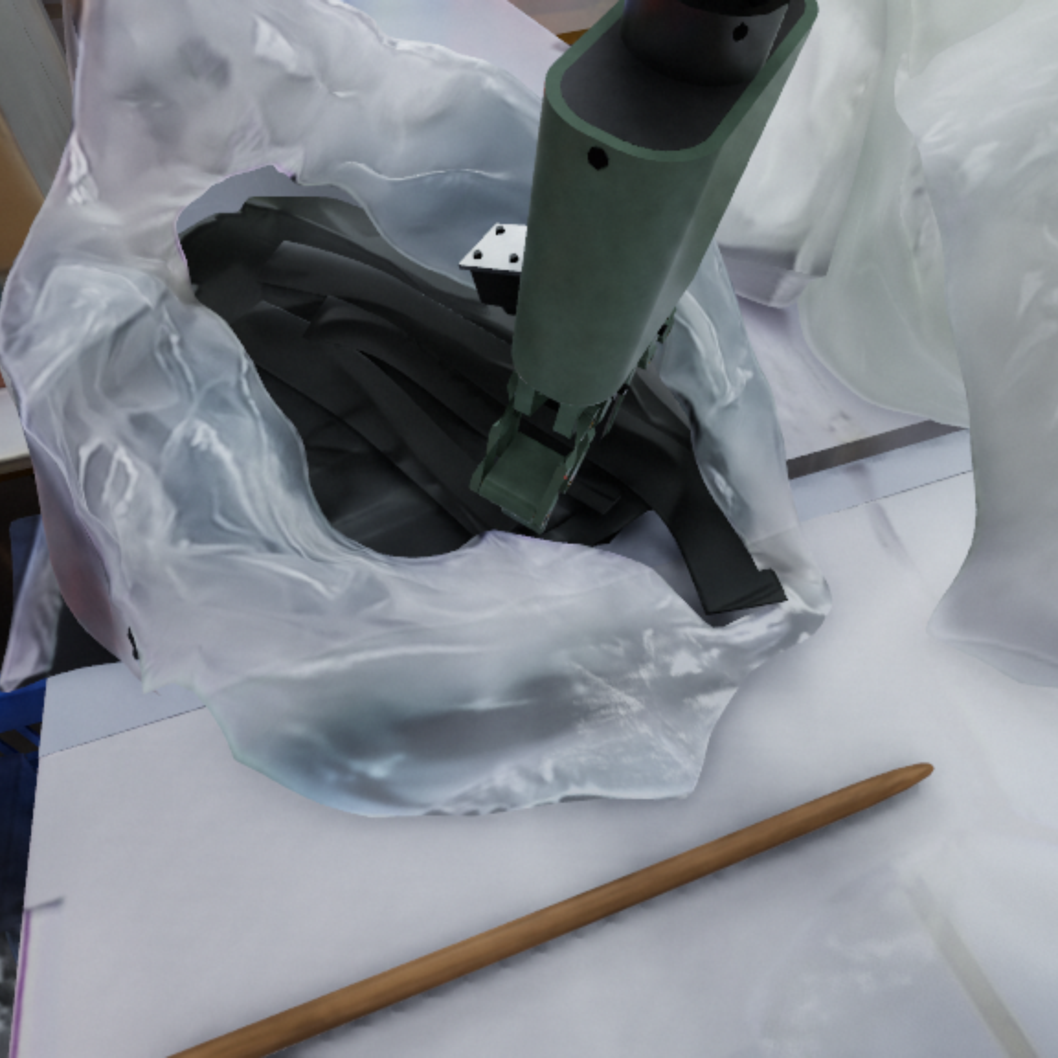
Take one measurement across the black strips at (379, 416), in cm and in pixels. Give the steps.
Physical span ≈ 3.5 cm
Opposite edges: (364, 437), (401, 389)
Span in the image = √((401 - 364)² + (437 - 389)²) = 61 px
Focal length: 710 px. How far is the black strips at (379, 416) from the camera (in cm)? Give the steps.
Distance = focal length × physical span / span in the image = 710 × 3.5 / 61 = 40.7 cm
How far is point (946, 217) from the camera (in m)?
0.254
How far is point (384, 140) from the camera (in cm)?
39.1
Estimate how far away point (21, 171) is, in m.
0.533
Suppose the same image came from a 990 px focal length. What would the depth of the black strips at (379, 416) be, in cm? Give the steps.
Distance = focal length × physical span / span in the image = 990 × 3.5 / 61 = 56.8 cm
